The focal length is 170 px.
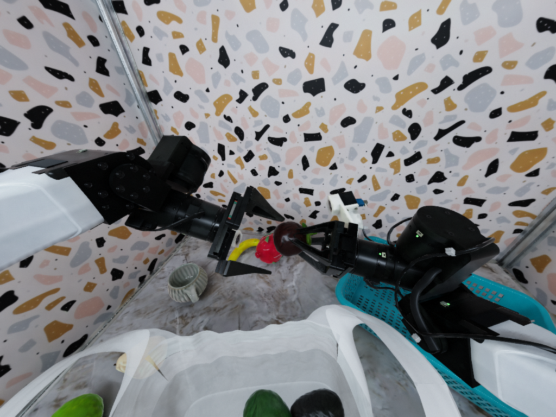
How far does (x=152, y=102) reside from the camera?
0.55 metres

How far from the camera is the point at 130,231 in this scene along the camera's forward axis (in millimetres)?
563

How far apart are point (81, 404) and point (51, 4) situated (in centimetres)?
78.9

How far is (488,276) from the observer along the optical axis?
1.718 ft

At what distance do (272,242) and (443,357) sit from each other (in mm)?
426

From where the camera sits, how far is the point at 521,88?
375 mm

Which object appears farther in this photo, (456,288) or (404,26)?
(404,26)

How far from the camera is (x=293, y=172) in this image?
0.59 metres

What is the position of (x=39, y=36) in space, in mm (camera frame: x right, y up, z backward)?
(-495, 358, -357)

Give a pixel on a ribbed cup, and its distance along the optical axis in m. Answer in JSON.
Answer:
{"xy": [187, 290], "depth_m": 0.463}

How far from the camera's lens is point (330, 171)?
0.57m

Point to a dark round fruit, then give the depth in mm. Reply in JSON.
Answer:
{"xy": [281, 233], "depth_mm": 277}

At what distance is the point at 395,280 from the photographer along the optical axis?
23.8cm

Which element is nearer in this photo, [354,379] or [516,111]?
[354,379]

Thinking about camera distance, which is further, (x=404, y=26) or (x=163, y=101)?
(x=163, y=101)

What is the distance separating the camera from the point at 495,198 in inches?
19.70

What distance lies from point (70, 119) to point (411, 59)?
0.81m

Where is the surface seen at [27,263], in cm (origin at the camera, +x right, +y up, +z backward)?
(-53.5, -11.8, -36.7)

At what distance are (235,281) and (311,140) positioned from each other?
501 millimetres
